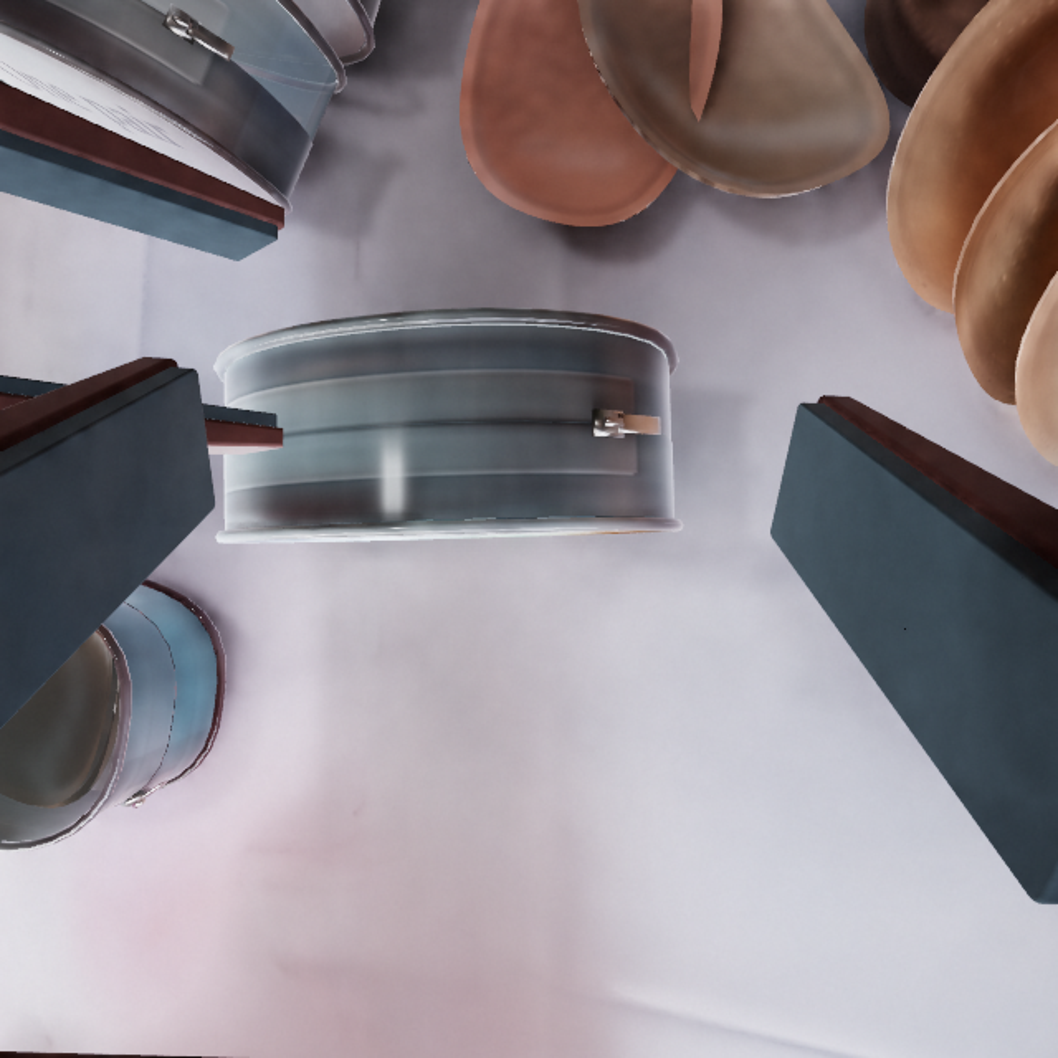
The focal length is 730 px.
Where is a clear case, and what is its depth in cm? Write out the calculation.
Position in the image: (549, 453)
Edge pixels: (443, 309), (449, 538)
Size in the image = sqrt((449 - 443)^2 + (538 - 309)^2) = 229 px
True size ≈ 6.3 cm
Distance from the camera = focal length * true size / size in the image = 730 * 6.3 / 229 = 20.1 cm
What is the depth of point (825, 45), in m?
0.276
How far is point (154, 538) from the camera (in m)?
0.083
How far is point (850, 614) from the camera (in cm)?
7.7
